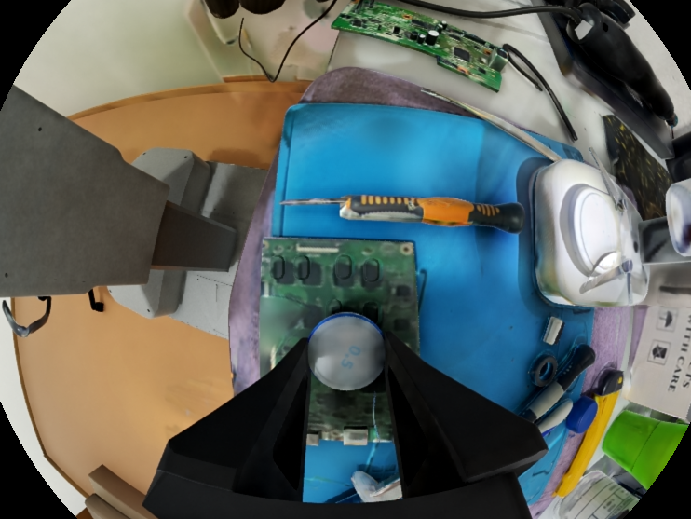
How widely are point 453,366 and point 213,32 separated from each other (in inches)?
43.66

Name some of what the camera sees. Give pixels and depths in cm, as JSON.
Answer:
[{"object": "black cord", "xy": [448, 8], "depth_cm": 14.5}, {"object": "green circuit board", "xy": [433, 42], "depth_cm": 14.2}]

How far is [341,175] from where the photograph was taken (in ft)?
0.447

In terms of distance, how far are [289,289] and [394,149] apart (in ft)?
0.313

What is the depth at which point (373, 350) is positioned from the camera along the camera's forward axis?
0.104 m

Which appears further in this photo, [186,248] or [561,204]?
[186,248]

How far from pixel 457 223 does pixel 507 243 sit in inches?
1.67

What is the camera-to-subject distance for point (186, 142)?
0.952m

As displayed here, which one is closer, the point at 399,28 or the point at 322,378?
the point at 322,378

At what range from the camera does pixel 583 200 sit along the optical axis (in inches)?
4.40

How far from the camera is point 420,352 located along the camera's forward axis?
131mm

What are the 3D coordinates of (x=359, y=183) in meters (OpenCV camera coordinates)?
(0.008, -0.041, 0.136)

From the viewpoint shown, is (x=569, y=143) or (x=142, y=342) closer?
(x=569, y=143)

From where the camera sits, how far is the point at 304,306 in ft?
0.416

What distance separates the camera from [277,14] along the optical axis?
537 millimetres

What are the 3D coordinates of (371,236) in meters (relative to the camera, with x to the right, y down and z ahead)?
(0.013, -0.012, 0.134)

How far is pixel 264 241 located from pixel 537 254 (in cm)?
15.8

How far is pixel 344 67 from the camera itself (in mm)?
142
